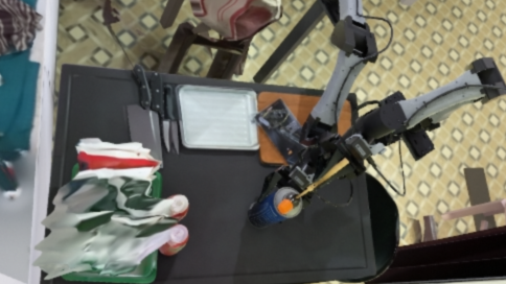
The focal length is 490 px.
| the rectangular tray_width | 20 centimeters |
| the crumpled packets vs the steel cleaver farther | the steel cleaver |
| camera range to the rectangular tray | 124 centimeters |
